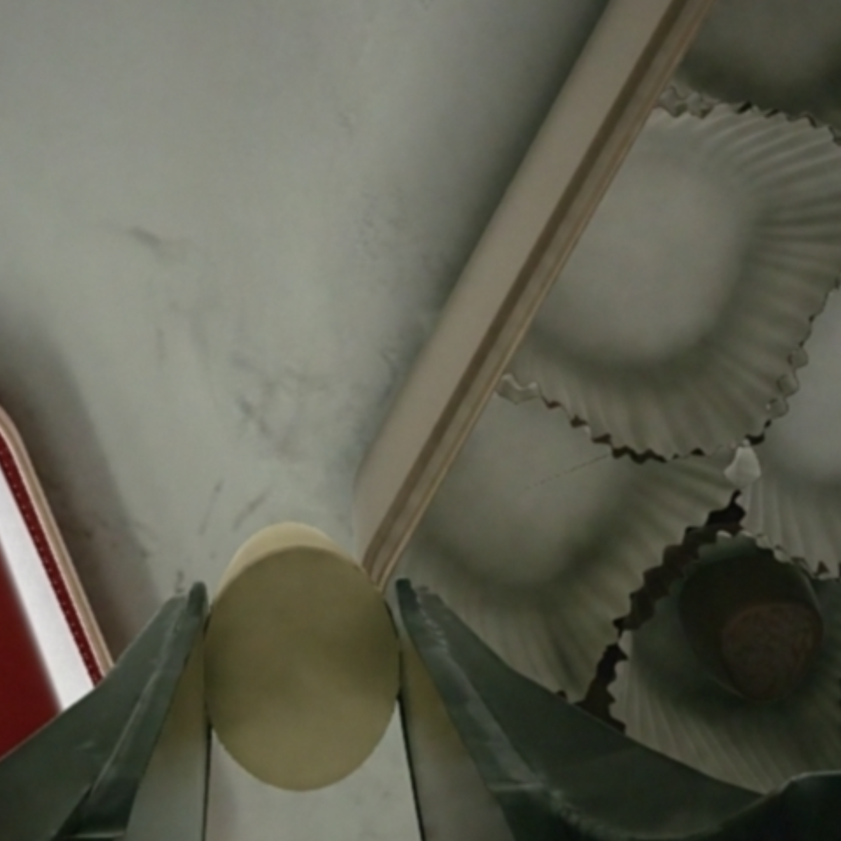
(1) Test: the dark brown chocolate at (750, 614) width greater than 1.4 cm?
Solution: Yes
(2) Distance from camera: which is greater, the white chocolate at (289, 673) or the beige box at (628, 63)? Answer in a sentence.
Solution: Of the white chocolate at (289, 673) and the beige box at (628, 63), the one sitting further away is the beige box.
